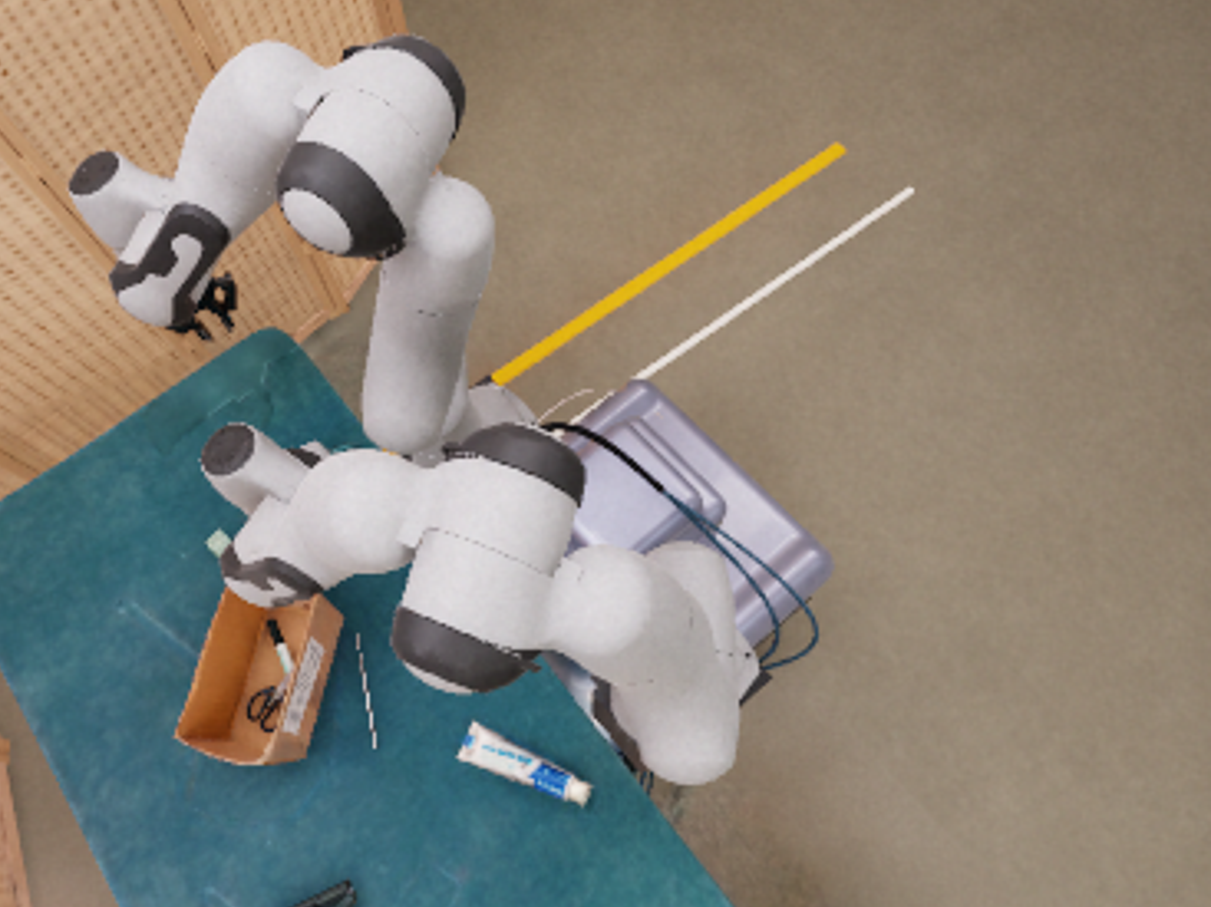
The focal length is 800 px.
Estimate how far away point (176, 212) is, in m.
0.809
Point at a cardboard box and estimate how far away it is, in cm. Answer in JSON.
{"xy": [222, 690], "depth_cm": 119.8}
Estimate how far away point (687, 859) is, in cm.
112.2
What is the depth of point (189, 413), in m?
1.436
